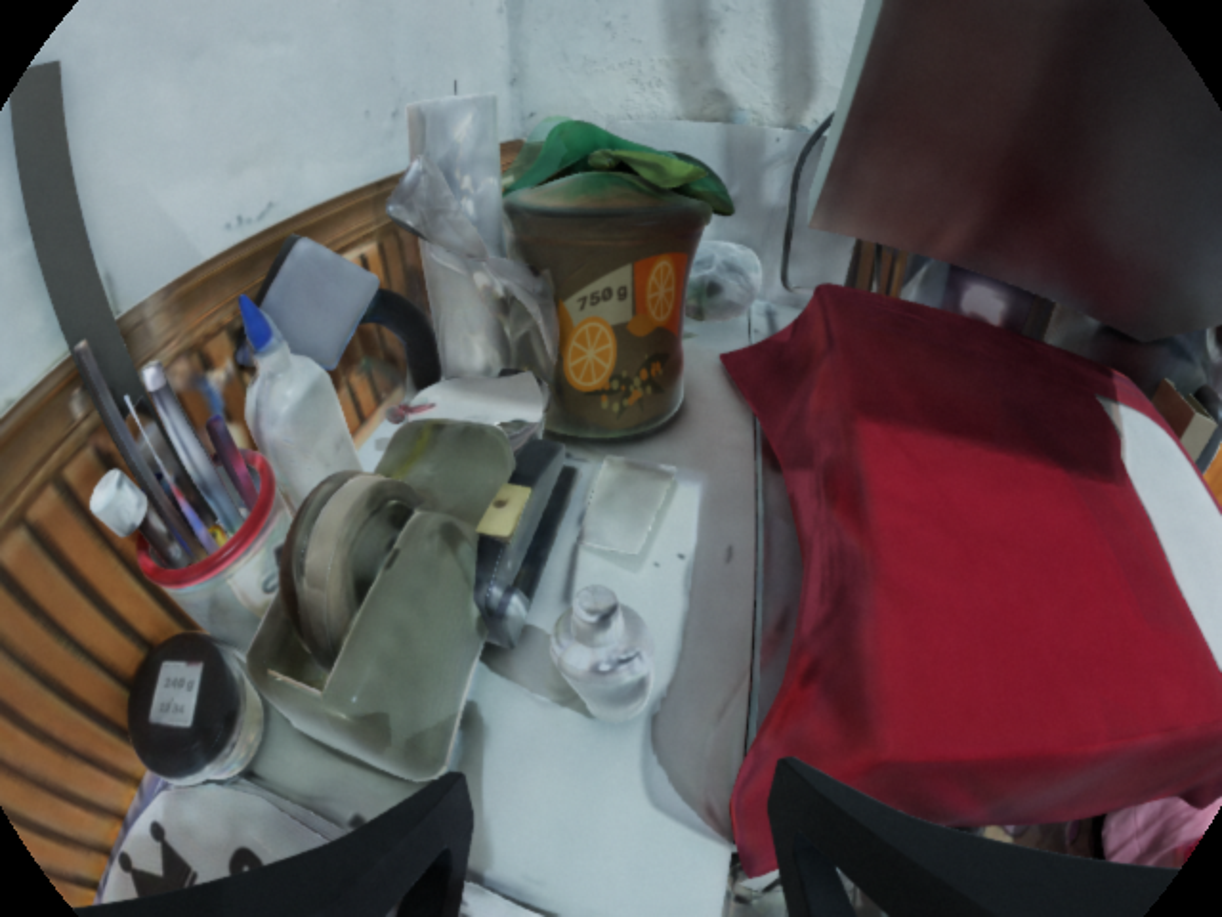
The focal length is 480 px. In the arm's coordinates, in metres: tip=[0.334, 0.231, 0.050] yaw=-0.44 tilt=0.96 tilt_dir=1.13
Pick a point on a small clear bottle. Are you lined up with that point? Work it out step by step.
Small clear bottle: pixel (613, 692)
Going straight down, the gripper lands at: (612, 842)
Error right in the picture ≈ -0.001 m
Error up in the picture ≈ 0.054 m
Picture right, in the arm's axes = (cos(yaw), sin(yaw)) = (cos(-0.44), sin(-0.44)) = (0.905, -0.426)
Picture up, in the arm's axes = (-sin(yaw), cos(yaw)) = (0.426, 0.905)
Move = error right × picture right + error up × picture up = -0.001 × (0.905, -0.426) + 0.054 × (0.426, 0.905) = (0.022, 0.049) m
Goal = tip + move = (0.334, 0.231) + (0.022, 0.049) = (0.356, 0.280) m
Distance to move = √(0.022² + 0.049²) = 0.054 m
Lined up (within 0.02 m)? 0.054 ≥ 0.02, so no
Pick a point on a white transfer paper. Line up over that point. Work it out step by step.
White transfer paper: pixel (1148, 469)
Going straight down, the gripper lands at: (612, 842)
Error right in the picture ≈ 0.399 m
Error up in the picture ≈ 0.132 m
Picture right, in the arm's axes = (cos(yaw), sin(yaw)) = (cos(-0.44), sin(-0.44)) = (0.905, -0.426)
Picture up, in the arm's axes = (-sin(yaw), cos(yaw)) = (0.426, 0.905)
Move = error right × picture right + error up × picture up = 0.399 × (0.905, -0.426) + 0.132 × (0.426, 0.905) = (0.417, -0.051) m
Goal = tip + move = (0.334, 0.231) + (0.417, -0.051) = (0.751, 0.180) m
Distance to move = √(0.417² + (-0.051)²) = 0.420 m
Lined up already (within 0.02 m)? 0.420 ≥ 0.02, so no
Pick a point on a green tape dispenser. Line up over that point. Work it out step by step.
Green tape dispenser: pixel (377, 646)
Going straight down, the gripper lands at: (612, 842)
Error right in the picture ≈ -0.086 m
Error up in the picture ≈ 0.054 m
Picture right, in the arm's axes = (cos(yaw), sin(yaw)) = (cos(-0.44), sin(-0.44)) = (0.905, -0.426)
Picture up, in the arm's axes = (-sin(yaw), cos(yaw)) = (0.426, 0.905)
Move = error right × picture right + error up × picture up = -0.086 × (0.905, -0.426) + 0.054 × (0.426, 0.905) = (-0.055, 0.086) m
Goal = tip + move = (0.334, 0.231) + (-0.055, 0.086) = (0.279, 0.317) m
Distance to move = √((-0.055)² + 0.086²) = 0.102 m
Lined up already (within 0.02 m)? 0.102 ≥ 0.02, so no
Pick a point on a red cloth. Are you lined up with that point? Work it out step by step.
Red cloth: pixel (999, 467)
Going straight down, the gripper lands at: (612, 842)
Error right in the picture ≈ 0.209 m
Error up in the picture ≈ 0.137 m
Picture right, in the arm's axes = (cos(yaw), sin(yaw)) = (cos(-0.44), sin(-0.44)) = (0.905, -0.426)
Picture up, in the arm's axes = (-sin(yaw), cos(yaw)) = (0.426, 0.905)
Move = error right × picture right + error up × picture up = 0.209 × (0.905, -0.426) + 0.137 × (0.426, 0.905) = (0.248, 0.035) m
Goal = tip + move = (0.334, 0.231) + (0.248, 0.035) = (0.582, 0.266) m
Distance to move = √(0.248² + 0.035²) = 0.250 m
Lined up (within 0.02 m)? 0.250 ≥ 0.02, so no
